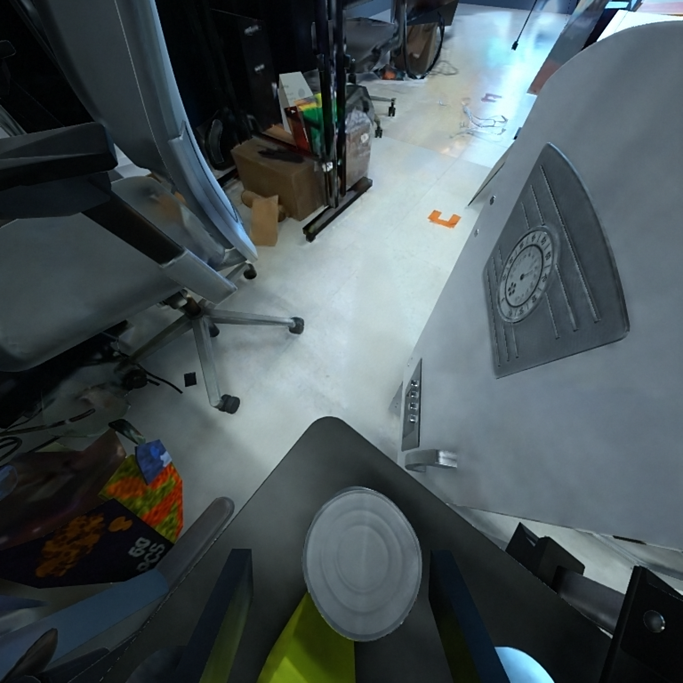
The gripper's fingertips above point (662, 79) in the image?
No.
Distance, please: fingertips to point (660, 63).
About 218 millimetres.
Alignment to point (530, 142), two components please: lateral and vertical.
Go 129 millimetres to the right and 210 millimetres up.
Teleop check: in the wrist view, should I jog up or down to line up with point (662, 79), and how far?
178 millimetres up in the tool frame.
